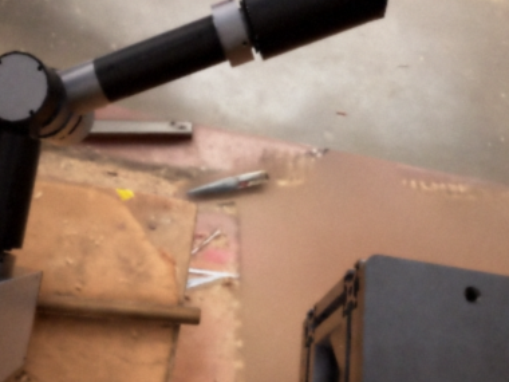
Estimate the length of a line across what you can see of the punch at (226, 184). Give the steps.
Actual span ≈ 10.9 cm
Endpoints: (186, 193), (267, 175)
Span in pixels = √((267 − 186)² + (193 − 175)²) = 83 px
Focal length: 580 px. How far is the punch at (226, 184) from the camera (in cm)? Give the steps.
Distance = focal length × actual span ÷ span in pixels = 580 × 10.9 ÷ 83 = 76.2 cm
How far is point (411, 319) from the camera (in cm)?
30.5
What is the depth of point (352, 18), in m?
0.412
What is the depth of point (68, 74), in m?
0.430
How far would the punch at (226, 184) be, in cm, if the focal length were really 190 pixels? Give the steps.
Distance = focal length × actual span ÷ span in pixels = 190 × 10.9 ÷ 83 = 25.0 cm
